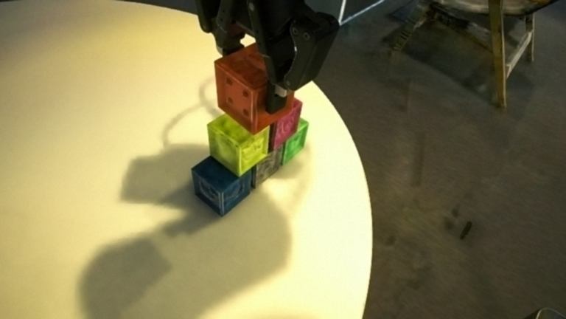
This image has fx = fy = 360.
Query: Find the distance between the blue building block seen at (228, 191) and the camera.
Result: ~45.0 cm
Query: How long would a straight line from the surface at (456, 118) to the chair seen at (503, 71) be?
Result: ~35.2 cm
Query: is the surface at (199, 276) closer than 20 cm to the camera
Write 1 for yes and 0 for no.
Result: 0
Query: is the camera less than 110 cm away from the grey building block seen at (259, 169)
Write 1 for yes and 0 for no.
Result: 1
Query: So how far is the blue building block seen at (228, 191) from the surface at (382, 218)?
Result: ~107.3 cm
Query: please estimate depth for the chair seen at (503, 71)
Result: ~189.3 cm
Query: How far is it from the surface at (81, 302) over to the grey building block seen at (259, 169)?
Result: ~25.0 cm
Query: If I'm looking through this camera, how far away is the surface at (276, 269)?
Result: ~42.6 cm
